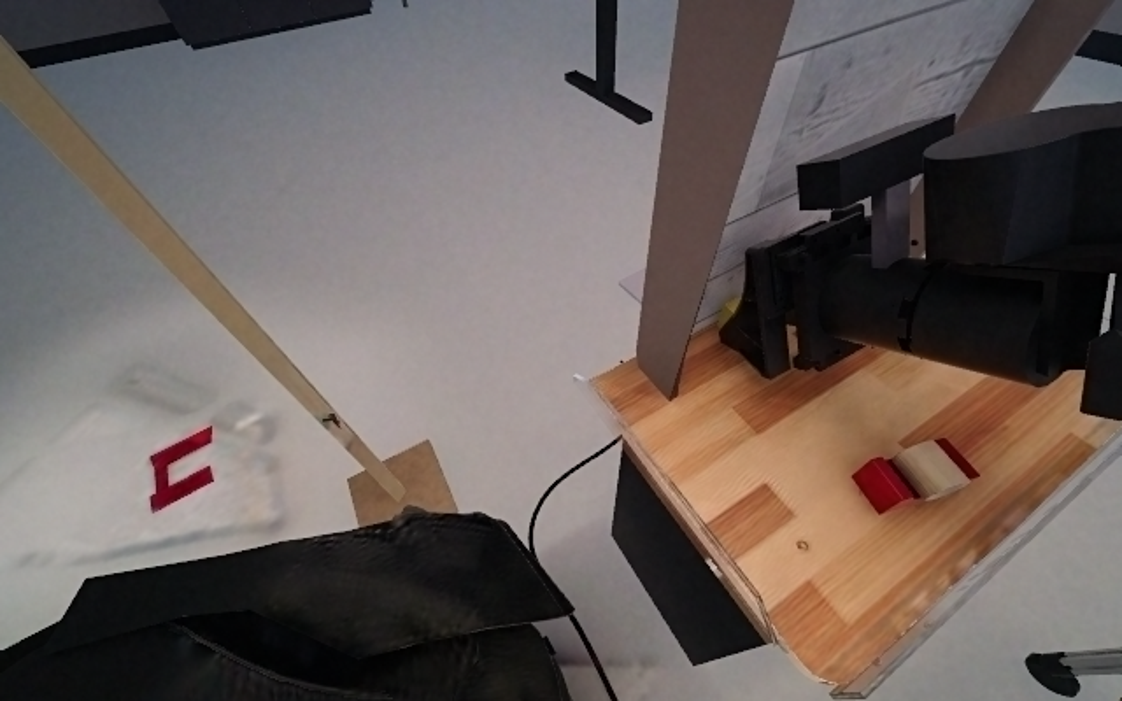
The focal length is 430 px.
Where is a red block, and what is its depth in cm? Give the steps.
Position in the image: (875, 488)
Edge pixels: (869, 501), (903, 475)
Span in pixels = sqrt((903 - 869)**2 + (501 - 475)**2) = 43 px
True span ~ 2.8 cm
Depth = focal length * true span / span in pixels = 430 * 2.8 / 43 = 28.0 cm
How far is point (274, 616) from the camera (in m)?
0.274
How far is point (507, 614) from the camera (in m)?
0.258
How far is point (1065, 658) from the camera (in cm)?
59.4
